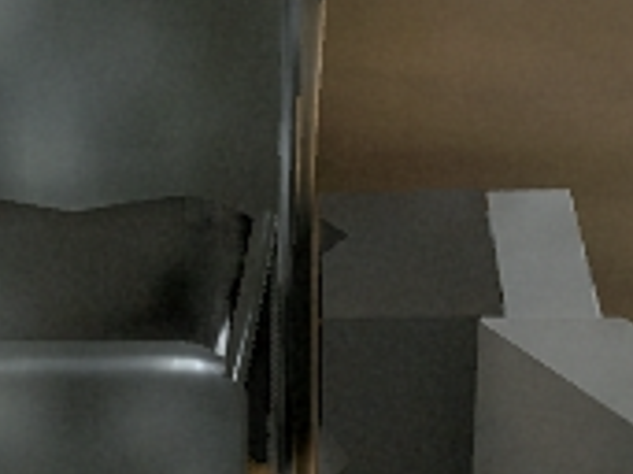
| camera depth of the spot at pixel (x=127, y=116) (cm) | 12 |
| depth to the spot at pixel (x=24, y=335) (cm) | 12 |
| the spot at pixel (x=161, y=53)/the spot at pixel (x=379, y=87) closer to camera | spot at pixel (x=161, y=53) |
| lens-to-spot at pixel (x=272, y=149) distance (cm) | 12 |
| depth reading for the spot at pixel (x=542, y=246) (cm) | 12 |
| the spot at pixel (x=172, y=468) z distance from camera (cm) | 13 |
